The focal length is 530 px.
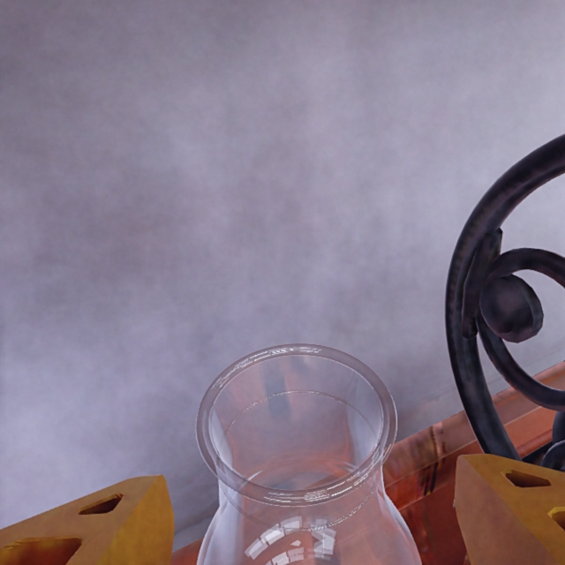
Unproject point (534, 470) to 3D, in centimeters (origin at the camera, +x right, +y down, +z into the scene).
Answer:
(3.9, 2.9, 8.1)

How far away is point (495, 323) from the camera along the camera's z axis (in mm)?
118

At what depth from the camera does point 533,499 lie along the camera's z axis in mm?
72

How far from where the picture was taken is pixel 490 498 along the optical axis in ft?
0.254

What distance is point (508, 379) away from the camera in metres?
0.123

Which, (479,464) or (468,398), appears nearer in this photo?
(479,464)

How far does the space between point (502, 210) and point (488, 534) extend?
2.40 inches

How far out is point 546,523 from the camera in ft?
0.216

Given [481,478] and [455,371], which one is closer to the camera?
[481,478]

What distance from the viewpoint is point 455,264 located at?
123 millimetres

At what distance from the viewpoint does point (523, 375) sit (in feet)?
0.397

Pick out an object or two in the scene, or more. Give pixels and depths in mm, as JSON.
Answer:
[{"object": "black coffee grinder", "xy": [474, 264], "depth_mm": 119}]

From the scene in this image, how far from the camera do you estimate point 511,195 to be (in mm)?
102

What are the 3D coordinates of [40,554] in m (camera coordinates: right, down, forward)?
(-0.034, 0.038, 0.074)

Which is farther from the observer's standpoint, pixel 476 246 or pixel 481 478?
pixel 476 246
